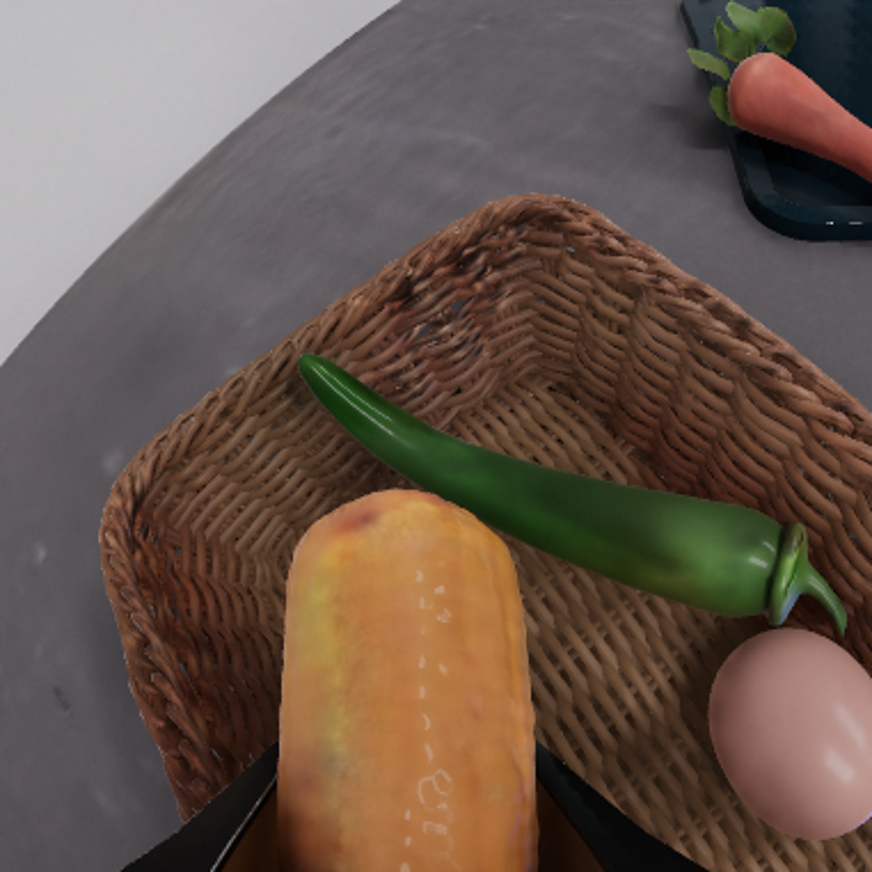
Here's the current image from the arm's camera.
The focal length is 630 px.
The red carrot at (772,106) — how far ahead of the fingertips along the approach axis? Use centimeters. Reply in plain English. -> It's 14.4 cm.
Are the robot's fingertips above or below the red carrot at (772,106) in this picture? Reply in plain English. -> The robot's fingertips appear below the red carrot at (772,106) in the picture.
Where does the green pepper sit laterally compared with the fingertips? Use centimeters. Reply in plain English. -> 4.9 cm right to line up with the green pepper.
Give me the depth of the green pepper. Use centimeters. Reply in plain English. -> Its depth is about 16.0 cm.
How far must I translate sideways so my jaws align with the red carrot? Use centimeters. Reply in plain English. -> Approximately 16.5 cm right.
